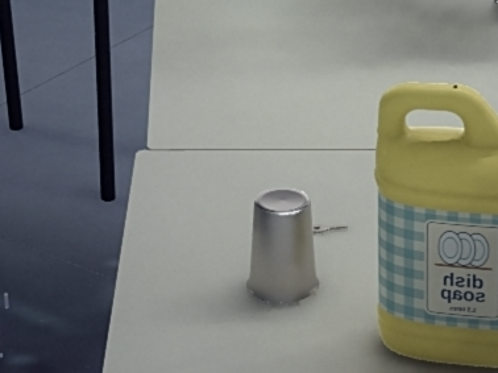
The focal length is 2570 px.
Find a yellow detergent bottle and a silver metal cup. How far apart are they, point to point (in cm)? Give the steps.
Yellow detergent bottle: pixel (453, 281), depth ≈ 198.3 cm
Silver metal cup: pixel (269, 261), depth ≈ 209.1 cm
Difference in the image plane ≈ 15.2 cm
Depth difference = 209.1 - 198.3 = 10.8 cm
Total distance = √(difference in the image plane² + depth difference²) = √(15.2² + 10.8²) = 18.6 cm
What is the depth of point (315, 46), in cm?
255.3
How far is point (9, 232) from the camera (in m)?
3.706
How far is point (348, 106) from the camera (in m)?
2.435
